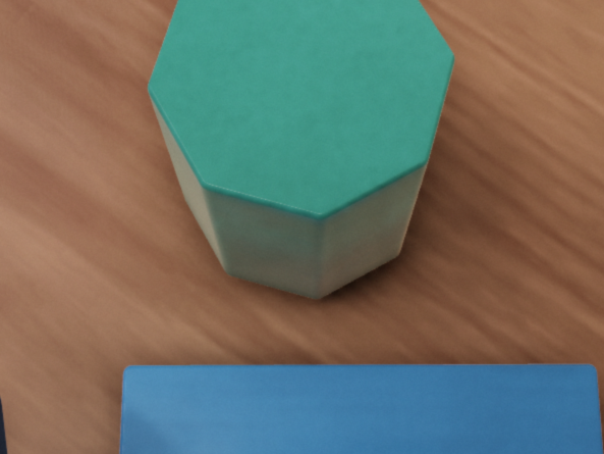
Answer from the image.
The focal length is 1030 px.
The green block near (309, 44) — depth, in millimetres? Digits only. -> 127
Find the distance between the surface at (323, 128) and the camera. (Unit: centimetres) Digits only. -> 12.3
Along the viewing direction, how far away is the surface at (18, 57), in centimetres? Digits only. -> 17.2
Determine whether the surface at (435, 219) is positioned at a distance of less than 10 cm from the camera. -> no
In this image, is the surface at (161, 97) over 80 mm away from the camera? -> yes
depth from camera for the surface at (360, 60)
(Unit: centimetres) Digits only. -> 12.6
